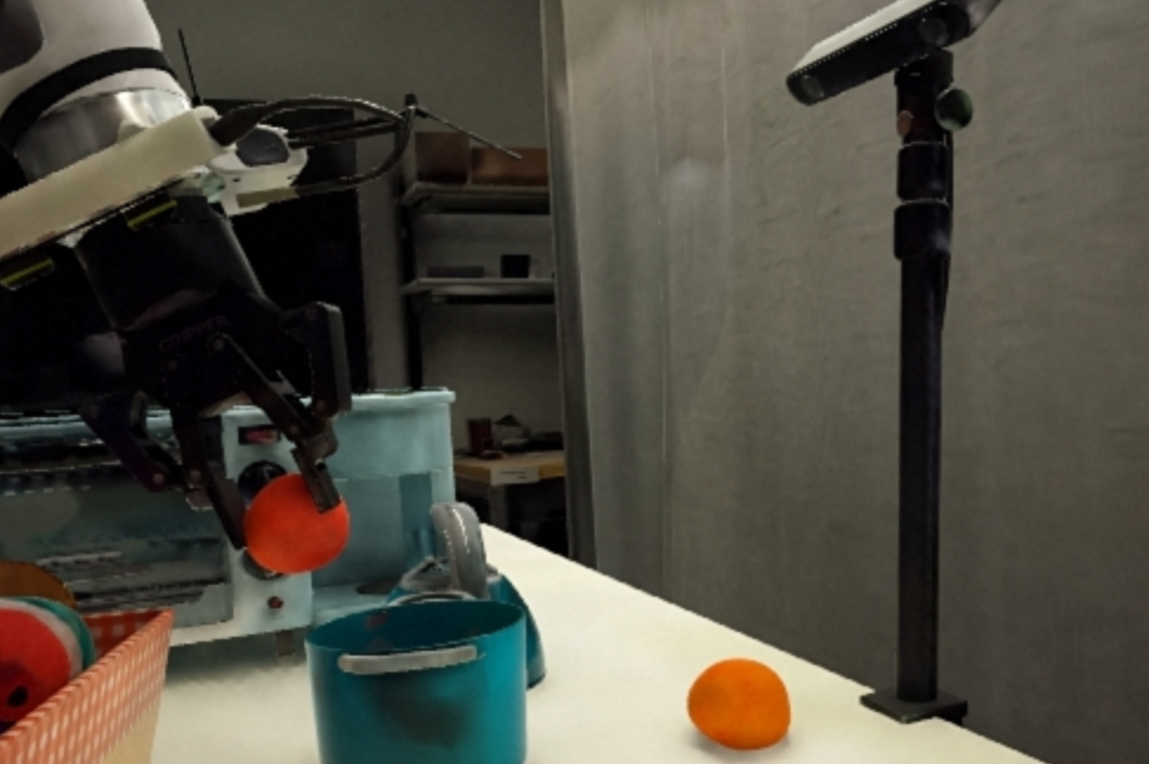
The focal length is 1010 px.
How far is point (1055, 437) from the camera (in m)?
1.055
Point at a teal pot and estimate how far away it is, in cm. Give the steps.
Location: (449, 729)
Edges: (311, 703), (526, 699)
Apparent size = √((526 - 311)² + (703 - 699)²) = 215 px
Real size ≈ 10.7 cm
Distance from the camera = focal length · real size / apparent size = 1010 · 10.7 / 215 = 50.3 cm
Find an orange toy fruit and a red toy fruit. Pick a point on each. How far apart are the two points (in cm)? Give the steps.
Orange toy fruit: pixel (737, 696), depth ≈ 54.2 cm
Red toy fruit: pixel (277, 536), depth ≈ 51.4 cm
Offset across the image ≈ 25.3 cm
Depth offset = 54.2 - 51.4 = 2.8 cm
Total distance = √(offset across the image² + depth offset²) = √(25.3² + 2.8²) = 25.5 cm
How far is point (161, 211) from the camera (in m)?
0.446
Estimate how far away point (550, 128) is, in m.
2.327
